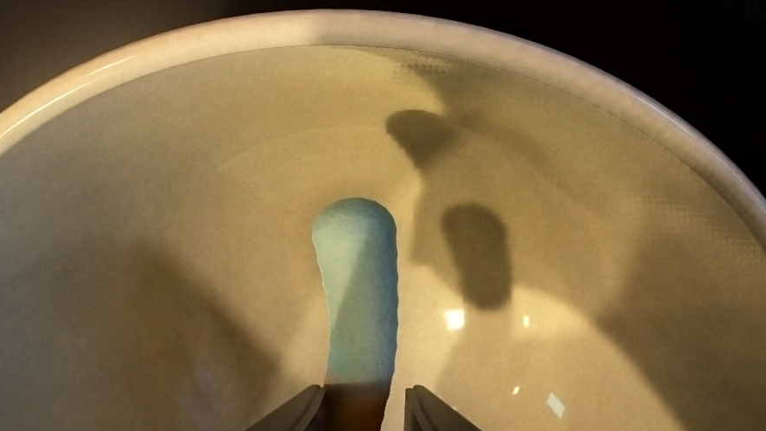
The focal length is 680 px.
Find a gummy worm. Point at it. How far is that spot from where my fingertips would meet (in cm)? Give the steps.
Where the fingertips would meet: at (362, 407), depth ~ 10.4 cm
Gummy worm: at (362, 235), depth ~ 8.9 cm
Forward = object depth - fingertip depth = 8.9 - 10.4 = -1.5 cm
Right of the fingertips ~ 0.0 cm
Down from the fingertips ~ -2.6 cm
Distance = sqrt(forward**2 + right**2 + down**2) = sqrt((-1.5)**2 + 0.0**2 + (-2.6)**2) = 3.0 cm
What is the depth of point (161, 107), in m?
0.082
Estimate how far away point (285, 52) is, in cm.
6.7
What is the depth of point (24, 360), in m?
0.100
